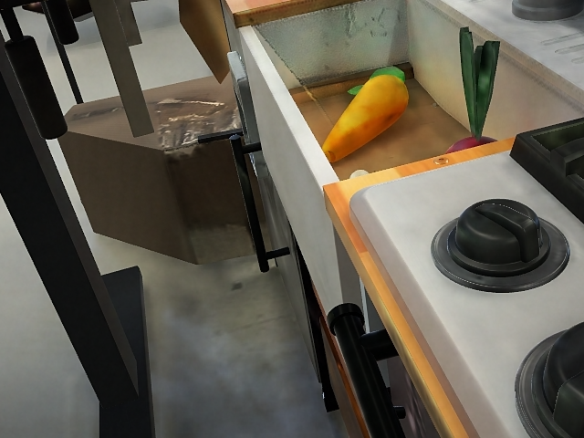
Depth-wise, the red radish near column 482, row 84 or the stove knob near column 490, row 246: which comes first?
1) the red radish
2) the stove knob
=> 2
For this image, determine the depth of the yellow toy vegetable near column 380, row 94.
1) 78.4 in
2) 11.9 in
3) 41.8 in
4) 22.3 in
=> 4
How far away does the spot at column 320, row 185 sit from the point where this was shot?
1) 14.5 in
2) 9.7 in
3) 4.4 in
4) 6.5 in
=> 1
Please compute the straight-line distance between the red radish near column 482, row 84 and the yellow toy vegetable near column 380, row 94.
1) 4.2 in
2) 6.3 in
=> 2
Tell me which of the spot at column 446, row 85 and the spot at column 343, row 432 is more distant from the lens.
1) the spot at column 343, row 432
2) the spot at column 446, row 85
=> 1
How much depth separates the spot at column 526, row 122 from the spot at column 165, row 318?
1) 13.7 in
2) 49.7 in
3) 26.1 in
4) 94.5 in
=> 3
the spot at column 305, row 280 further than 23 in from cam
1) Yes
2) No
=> 1
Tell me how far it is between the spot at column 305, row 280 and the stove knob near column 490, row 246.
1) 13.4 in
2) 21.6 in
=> 2
